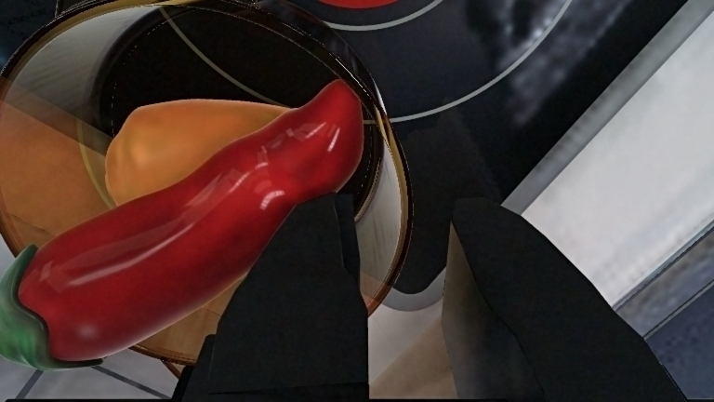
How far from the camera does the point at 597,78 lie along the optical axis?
0.128m

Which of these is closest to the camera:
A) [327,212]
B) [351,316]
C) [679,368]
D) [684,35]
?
[351,316]

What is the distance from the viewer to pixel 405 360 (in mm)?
175

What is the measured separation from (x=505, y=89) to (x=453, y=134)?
0.017 metres

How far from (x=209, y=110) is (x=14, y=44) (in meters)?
0.057

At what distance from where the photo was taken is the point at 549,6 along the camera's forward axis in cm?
12.0

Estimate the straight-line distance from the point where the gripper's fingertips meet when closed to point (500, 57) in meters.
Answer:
0.059

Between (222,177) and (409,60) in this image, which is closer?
(222,177)

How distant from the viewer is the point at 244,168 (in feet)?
0.304

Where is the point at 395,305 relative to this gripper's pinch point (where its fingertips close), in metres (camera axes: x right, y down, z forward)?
(0.004, 0.023, 0.066)

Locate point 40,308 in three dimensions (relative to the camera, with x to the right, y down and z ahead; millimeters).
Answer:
(-56, 19, 93)

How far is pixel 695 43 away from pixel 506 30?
48 millimetres

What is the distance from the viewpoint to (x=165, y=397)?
14.0cm

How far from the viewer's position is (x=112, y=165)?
0.111 meters

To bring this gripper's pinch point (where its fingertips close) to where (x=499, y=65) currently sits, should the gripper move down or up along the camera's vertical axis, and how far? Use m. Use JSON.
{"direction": "up", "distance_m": 0.043}

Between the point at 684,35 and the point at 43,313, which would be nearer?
the point at 43,313

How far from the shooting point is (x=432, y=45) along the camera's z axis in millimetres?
125

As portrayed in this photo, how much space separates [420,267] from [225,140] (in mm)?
74

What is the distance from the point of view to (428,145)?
138mm

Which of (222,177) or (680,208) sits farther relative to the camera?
(680,208)

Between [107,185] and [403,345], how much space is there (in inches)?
4.27

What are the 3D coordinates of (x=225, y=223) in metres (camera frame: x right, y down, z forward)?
(-0.024, 0.004, 0.093)

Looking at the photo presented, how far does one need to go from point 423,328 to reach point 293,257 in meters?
0.113

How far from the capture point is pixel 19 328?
0.094m

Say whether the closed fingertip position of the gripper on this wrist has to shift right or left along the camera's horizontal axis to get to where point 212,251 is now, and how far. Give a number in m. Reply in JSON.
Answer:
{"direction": "left", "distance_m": 0.034}

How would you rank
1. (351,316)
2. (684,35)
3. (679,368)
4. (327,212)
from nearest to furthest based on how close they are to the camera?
(351,316) → (327,212) → (684,35) → (679,368)

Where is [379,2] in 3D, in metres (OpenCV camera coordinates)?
(0.005, -0.046, 0.121)
